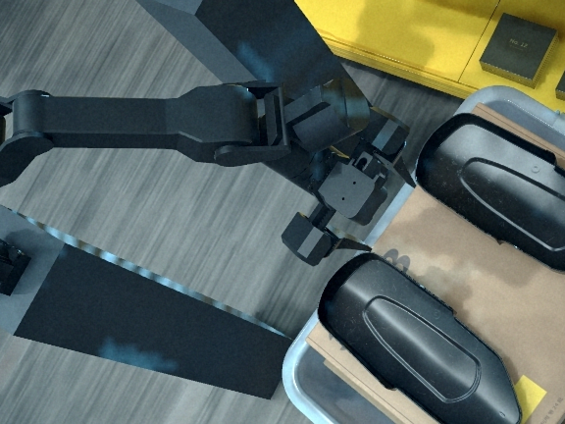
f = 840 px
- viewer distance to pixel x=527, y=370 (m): 1.105
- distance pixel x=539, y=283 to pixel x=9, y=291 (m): 0.719
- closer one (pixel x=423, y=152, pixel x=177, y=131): pixel x=177, y=131
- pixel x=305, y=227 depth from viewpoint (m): 0.925
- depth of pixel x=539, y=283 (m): 1.128
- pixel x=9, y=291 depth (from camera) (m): 1.146
